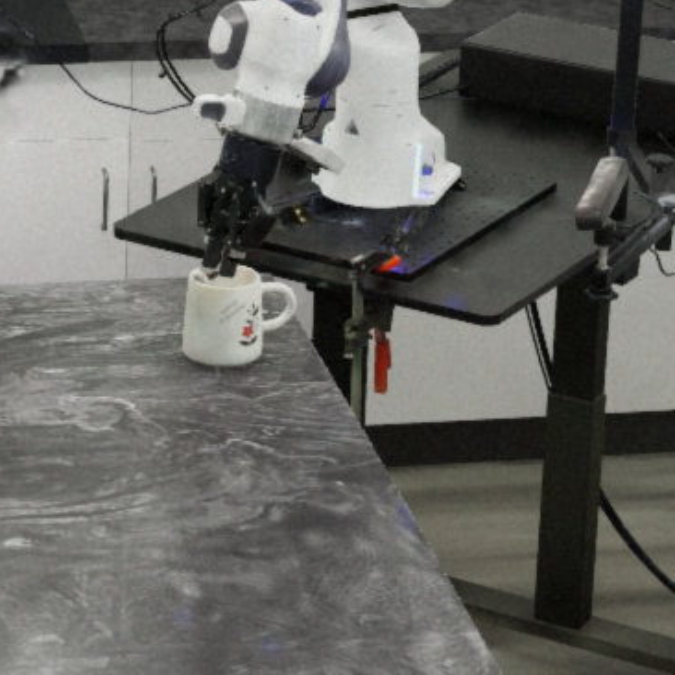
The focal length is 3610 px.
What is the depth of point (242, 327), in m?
4.48
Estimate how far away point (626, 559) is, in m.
6.29
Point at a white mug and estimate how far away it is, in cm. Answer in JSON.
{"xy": [235, 312], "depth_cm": 446.8}
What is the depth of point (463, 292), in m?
4.77
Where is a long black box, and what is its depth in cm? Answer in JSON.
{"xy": [502, 67], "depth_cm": 548.9}
